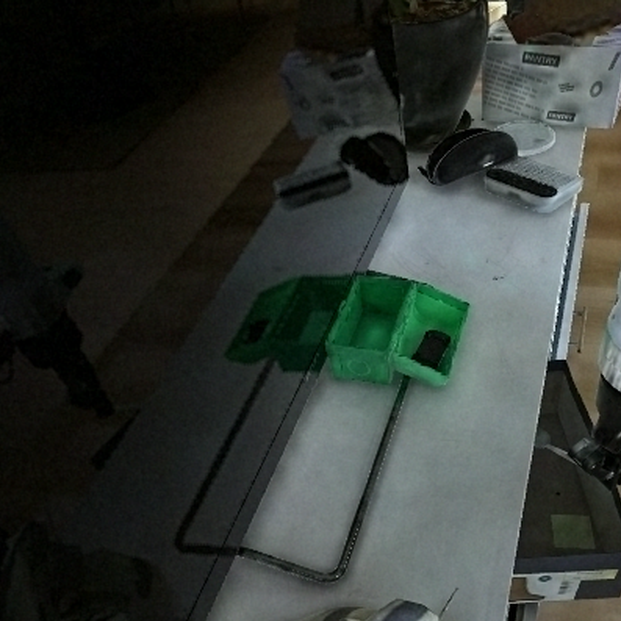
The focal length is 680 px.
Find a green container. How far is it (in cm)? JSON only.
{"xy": [402, 312], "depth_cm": 83.7}
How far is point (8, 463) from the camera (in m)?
0.379
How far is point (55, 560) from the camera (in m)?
0.422
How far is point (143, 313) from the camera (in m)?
0.481
